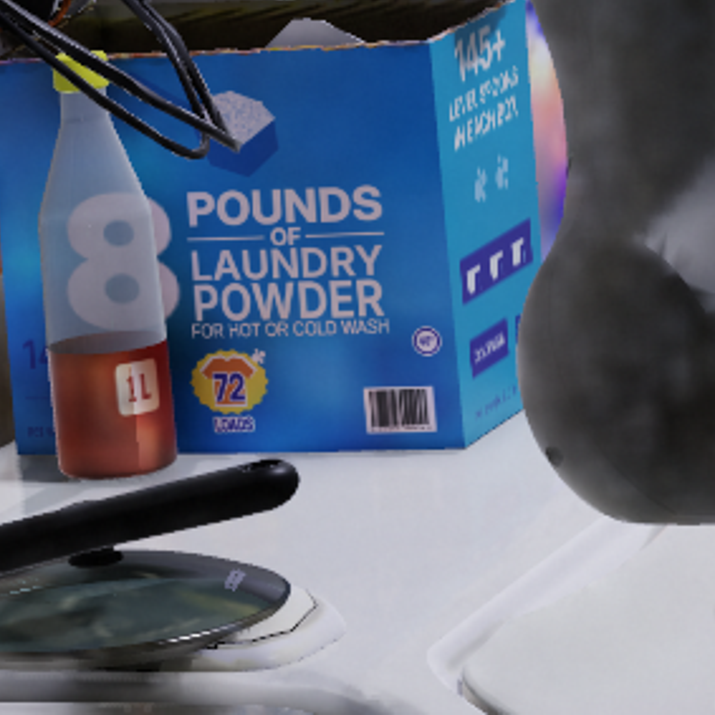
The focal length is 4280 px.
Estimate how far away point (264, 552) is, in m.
2.260
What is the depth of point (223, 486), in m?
1.808
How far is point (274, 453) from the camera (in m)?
2.511
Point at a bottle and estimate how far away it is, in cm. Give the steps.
Pixel: (122, 385)
Edge pixels: (43, 290), (158, 278)
Apparent span = sqrt((158 - 43)**2 + (290 - 278)**2) = 116 px
Actual span ~ 6.7 cm
Distance from the camera = focal length * actual span / apparent span = 4280 * 6.7 / 116 = 247.2 cm
